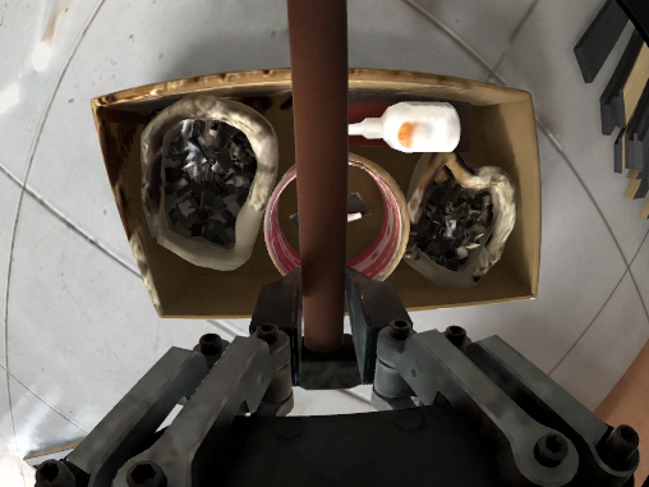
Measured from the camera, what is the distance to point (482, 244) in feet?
0.690

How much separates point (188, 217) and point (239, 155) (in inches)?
2.05

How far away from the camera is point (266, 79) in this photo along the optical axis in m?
0.148

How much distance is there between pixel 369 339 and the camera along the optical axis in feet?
0.263

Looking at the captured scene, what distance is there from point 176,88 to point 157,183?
0.192ft

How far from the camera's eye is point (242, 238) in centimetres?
18.4

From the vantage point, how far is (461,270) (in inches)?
8.61

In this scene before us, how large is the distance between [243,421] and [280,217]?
185mm

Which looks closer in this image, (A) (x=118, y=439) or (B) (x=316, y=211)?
(A) (x=118, y=439)

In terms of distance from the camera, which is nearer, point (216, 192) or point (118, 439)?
point (118, 439)

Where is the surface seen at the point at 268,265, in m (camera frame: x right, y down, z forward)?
(-0.041, 0.016, 0.235)

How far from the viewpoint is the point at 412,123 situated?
160mm

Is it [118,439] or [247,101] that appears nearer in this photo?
[118,439]

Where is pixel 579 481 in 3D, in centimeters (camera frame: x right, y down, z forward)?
(3.9, 3.4, 2.7)

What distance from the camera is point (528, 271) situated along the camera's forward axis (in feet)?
0.638

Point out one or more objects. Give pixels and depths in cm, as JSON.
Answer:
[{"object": "frame moulding", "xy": [625, 99], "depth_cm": 18.5}, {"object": "tape roll", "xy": [380, 257], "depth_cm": 20.7}]

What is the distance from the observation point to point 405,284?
0.215 metres

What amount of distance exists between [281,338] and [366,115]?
0.506ft
